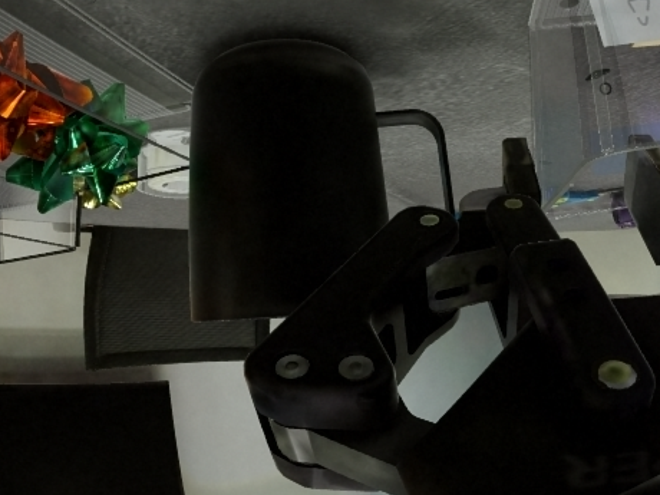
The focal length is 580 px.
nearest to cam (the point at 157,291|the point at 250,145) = point at 250,145
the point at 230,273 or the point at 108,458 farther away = point at 108,458
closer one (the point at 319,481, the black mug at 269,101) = point at 319,481
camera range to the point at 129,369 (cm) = 171.8
